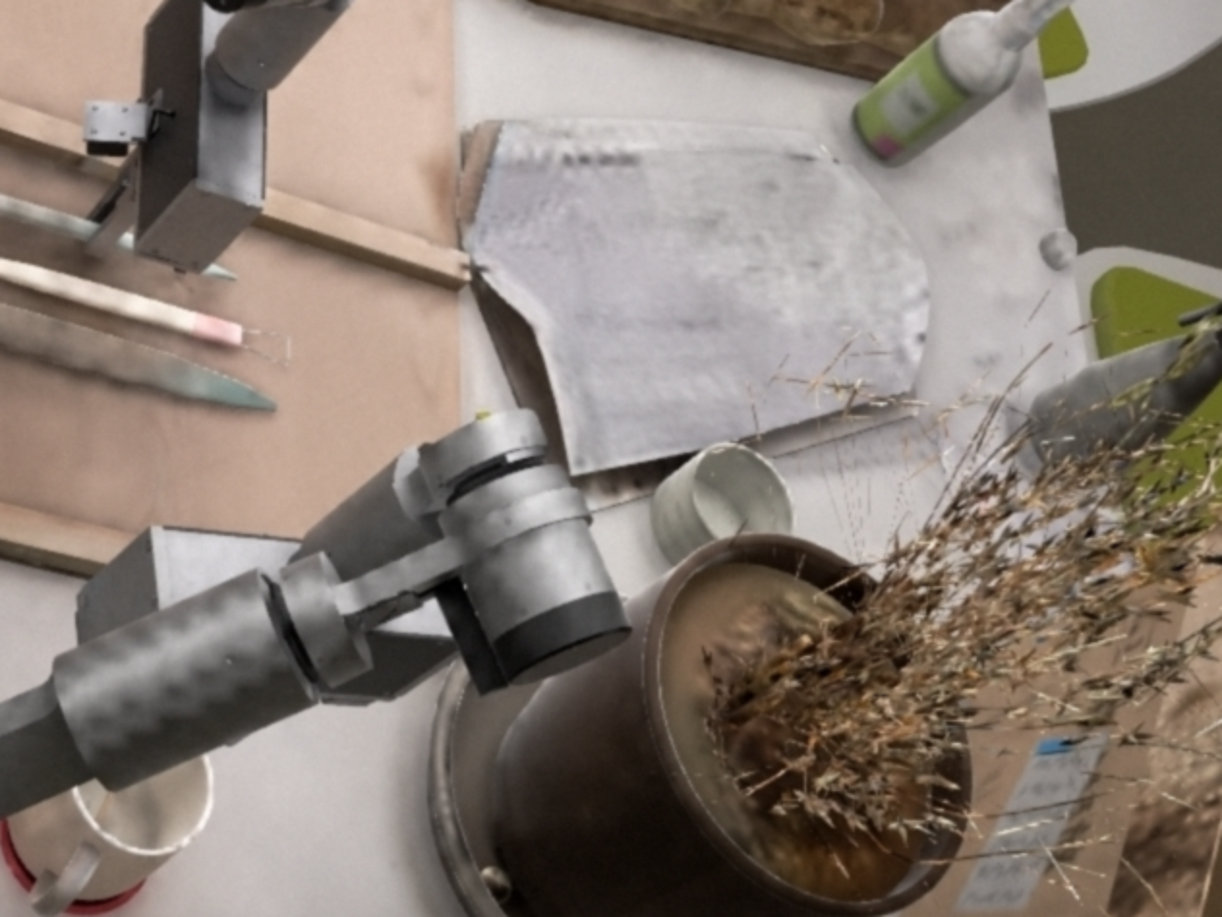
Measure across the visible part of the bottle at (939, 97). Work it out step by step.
Actual size ≈ 6.4 cm
Edges: (906, 58), (961, 123)
Size in pixels = √((961 − 906)² + (123 − 58)²) = 85 px
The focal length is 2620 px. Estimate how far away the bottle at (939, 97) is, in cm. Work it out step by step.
Depth = focal length × actual size / size in pixels = 2620 × 6.4 / 85 = 197.3 cm
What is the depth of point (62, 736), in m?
1.04
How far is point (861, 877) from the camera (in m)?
1.44
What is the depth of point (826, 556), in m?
1.51
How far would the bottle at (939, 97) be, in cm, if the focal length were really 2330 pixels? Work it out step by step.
Depth = focal length × actual size / size in pixels = 2330 × 6.4 / 85 = 175.4 cm
